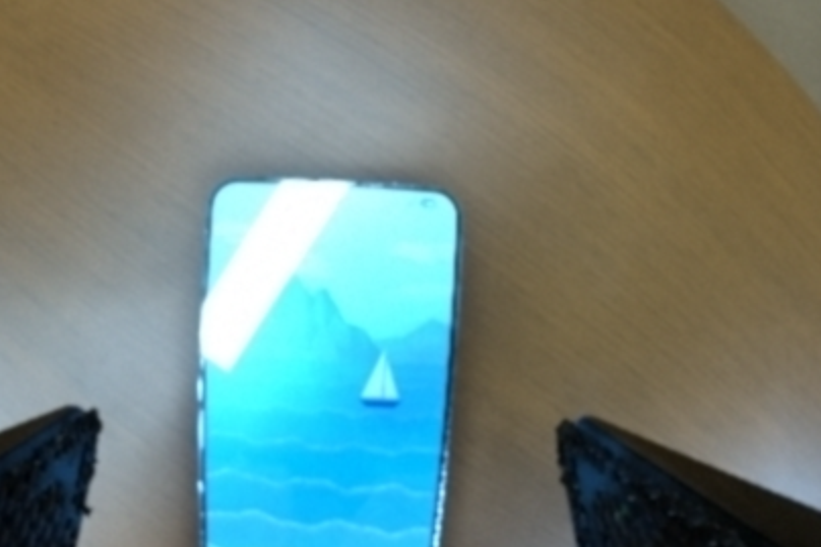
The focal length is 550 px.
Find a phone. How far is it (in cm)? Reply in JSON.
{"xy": [372, 277], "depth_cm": 14.8}
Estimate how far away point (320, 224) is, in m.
0.148
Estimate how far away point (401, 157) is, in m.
0.158
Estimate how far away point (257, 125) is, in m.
0.157
